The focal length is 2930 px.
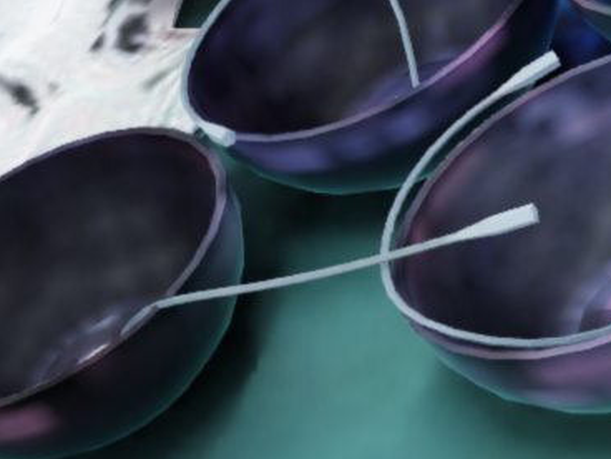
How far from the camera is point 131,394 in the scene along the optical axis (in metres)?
0.526

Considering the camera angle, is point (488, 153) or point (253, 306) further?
point (253, 306)

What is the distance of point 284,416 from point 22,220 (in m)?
0.081

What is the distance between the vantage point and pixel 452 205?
0.513 meters

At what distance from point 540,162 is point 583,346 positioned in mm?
71

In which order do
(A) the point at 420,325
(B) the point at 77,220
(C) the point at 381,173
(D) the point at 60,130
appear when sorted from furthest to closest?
(D) the point at 60,130
(B) the point at 77,220
(C) the point at 381,173
(A) the point at 420,325

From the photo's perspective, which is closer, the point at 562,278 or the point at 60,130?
the point at 562,278

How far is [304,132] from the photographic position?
0.541 meters

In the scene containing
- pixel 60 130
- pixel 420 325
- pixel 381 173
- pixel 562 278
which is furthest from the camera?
pixel 60 130

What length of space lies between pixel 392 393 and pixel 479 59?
2.51 inches

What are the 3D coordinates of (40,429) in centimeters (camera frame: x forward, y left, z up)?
(52.5, 4.7, -3.6)

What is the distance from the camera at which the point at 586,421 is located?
49.4 centimetres

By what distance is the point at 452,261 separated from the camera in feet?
1.672

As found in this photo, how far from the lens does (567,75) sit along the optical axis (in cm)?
51.6

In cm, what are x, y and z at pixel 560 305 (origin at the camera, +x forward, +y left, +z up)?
(51.2, -4.5, -1.3)

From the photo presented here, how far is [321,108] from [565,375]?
0.480ft

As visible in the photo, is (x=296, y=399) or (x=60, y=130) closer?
(x=296, y=399)

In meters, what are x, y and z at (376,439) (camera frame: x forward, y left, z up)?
(0.517, -0.012, -0.037)

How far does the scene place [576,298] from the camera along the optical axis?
51.2cm

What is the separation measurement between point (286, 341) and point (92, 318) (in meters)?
0.048

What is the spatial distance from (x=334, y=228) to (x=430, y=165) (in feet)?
0.103

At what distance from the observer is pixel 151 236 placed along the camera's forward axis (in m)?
0.579

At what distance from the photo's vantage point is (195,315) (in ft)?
1.729
